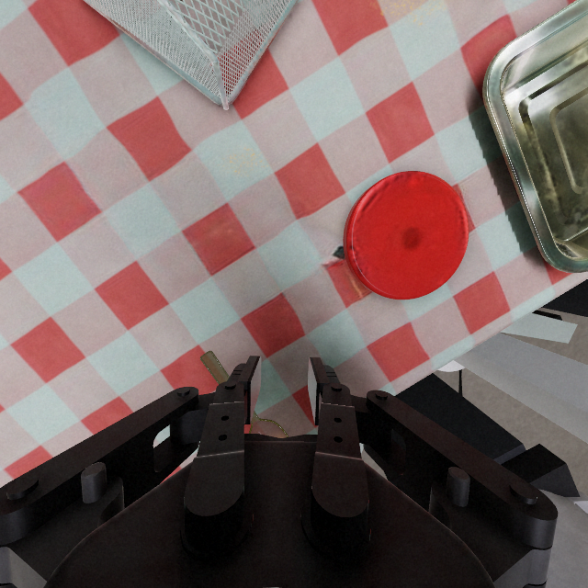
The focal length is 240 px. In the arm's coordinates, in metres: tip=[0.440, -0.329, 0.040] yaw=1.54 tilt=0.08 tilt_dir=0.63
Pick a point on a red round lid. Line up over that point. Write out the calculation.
Red round lid: at (402, 239)
Spot straight below the gripper: (282, 340)
Gap right in the image ≈ 0.089 m
Gap up in the image ≈ 0.087 m
Image right, in the arm's axes = (cos(yaw), sin(yaw)) = (cos(1.54), sin(1.54)) = (0.031, 1.000)
Image up, in the arm's axes = (-sin(yaw), cos(yaw)) = (-1.000, 0.031)
Move = gap right * image right + gap up * image up = 0.089 * (0.031, 1.000) + 0.087 * (-1.000, 0.031) = (-0.084, 0.092) m
Target = tip + move = (0.440, -0.329) + (-0.084, 0.092) = (0.356, -0.237) m
Length of the move = sqrt((-0.084)^2 + 0.092^2) = 0.125 m
Already lined up (within 0.02 m)? 0.125 >= 0.02, so no
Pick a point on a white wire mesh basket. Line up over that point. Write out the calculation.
White wire mesh basket: at (211, 55)
Spot straight below the gripper: (282, 340)
Gap right in the image ≈ -0.044 m
Gap up in the image ≈ 0.180 m
Image right, in the arm's axes = (cos(yaw), sin(yaw)) = (cos(1.54), sin(1.54)) = (0.031, 1.000)
Image up, in the arm's axes = (-sin(yaw), cos(yaw)) = (-1.000, 0.031)
Move = gap right * image right + gap up * image up = -0.044 * (0.031, 1.000) + 0.180 * (-1.000, 0.031) = (-0.181, -0.038) m
Target = tip + move = (0.440, -0.329) + (-0.181, -0.038) = (0.259, -0.367) m
Length of the move = sqrt((-0.181)^2 + (-0.038)^2) = 0.185 m
Already lined up (within 0.02 m)? 0.185 >= 0.02, so no
